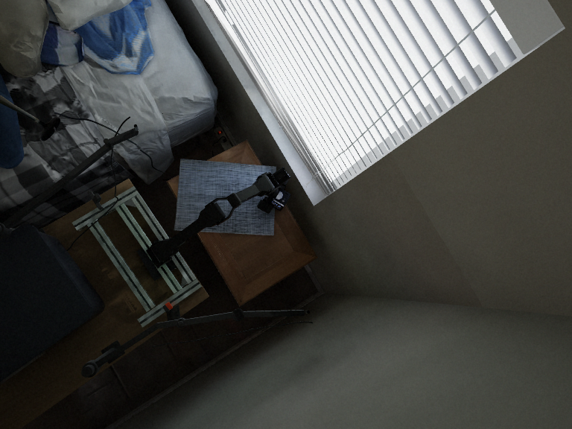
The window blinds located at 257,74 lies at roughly 5.8 feet from the camera.
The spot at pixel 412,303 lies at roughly 4.6 feet from the camera.
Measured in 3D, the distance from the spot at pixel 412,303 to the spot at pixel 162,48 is 5.1 feet.
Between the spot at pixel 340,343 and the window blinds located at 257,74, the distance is 3.8 feet.
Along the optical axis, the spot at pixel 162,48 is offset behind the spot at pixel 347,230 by 0.9 feet.
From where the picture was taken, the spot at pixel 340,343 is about 4.6 feet away.
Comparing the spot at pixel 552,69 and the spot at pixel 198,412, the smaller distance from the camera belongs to the spot at pixel 552,69.
